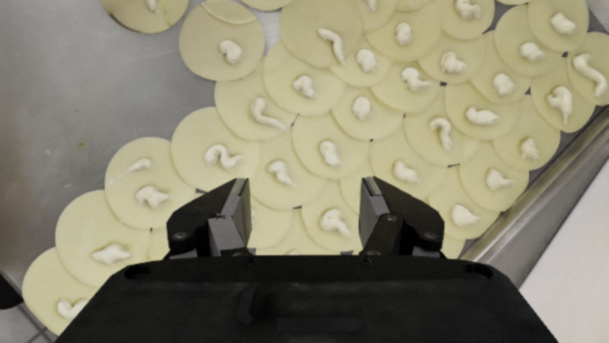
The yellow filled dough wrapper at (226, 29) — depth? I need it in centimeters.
37.5 centimeters
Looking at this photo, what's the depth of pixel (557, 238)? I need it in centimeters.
38.8 centimeters
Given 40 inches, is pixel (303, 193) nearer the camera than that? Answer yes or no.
Yes
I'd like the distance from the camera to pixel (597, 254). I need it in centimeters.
33.2 centimeters
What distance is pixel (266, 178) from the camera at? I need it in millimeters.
371 millimeters
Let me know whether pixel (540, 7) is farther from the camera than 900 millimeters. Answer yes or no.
No
